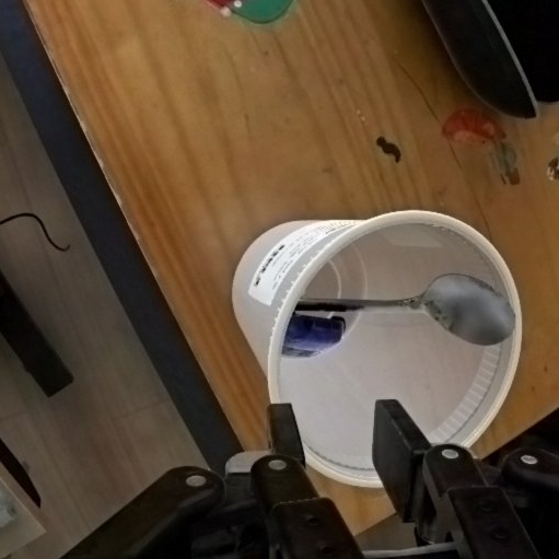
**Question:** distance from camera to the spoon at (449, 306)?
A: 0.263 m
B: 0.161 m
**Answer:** A

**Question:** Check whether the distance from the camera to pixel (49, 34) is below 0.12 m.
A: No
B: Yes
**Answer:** A

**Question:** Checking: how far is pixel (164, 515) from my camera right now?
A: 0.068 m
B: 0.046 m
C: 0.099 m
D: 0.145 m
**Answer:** C

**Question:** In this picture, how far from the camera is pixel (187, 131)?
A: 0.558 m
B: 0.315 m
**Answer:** B

